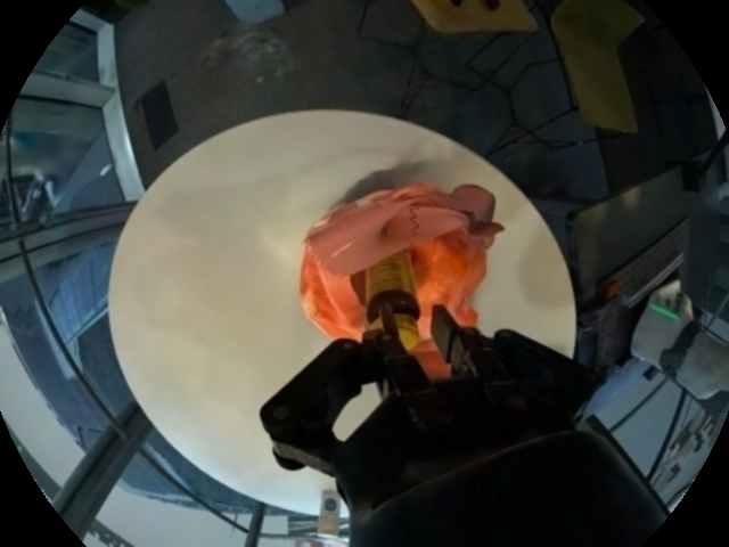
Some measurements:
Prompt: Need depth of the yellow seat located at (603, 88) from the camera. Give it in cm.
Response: 51.5 cm

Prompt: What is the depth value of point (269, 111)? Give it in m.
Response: 1.161 m

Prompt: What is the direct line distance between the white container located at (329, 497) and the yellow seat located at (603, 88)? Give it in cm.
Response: 148.9 cm

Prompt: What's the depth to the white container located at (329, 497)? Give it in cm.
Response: 45.2 cm

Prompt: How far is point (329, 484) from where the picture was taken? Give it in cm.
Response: 46.3 cm

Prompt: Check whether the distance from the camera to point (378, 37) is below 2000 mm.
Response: Yes

